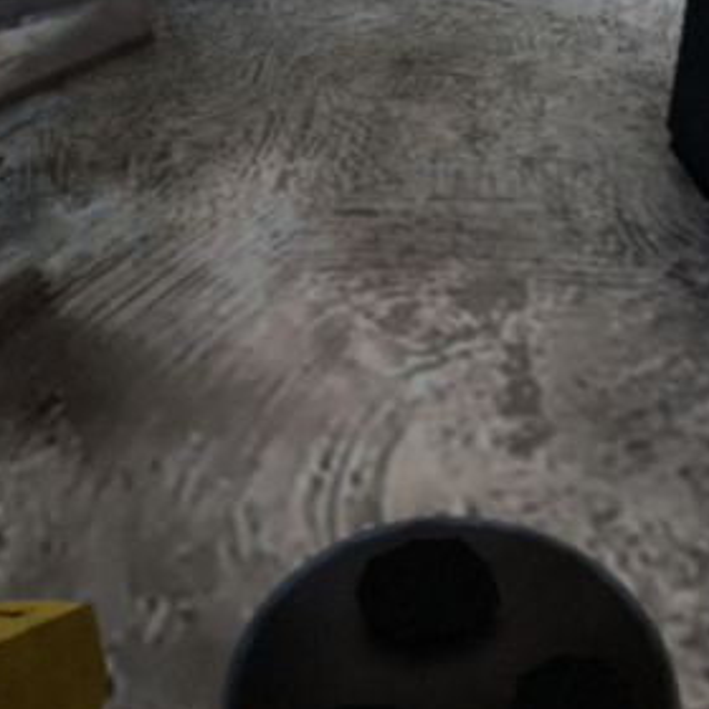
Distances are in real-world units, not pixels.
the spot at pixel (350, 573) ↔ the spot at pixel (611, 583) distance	0.035 metres
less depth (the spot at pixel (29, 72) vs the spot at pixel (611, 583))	The spot at pixel (611, 583)
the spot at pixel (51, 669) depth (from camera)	0.079 metres
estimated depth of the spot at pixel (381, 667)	0.089 metres
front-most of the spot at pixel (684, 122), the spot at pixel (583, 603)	The spot at pixel (583, 603)
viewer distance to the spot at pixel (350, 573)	0.101 metres
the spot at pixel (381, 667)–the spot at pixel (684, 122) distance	0.238 metres
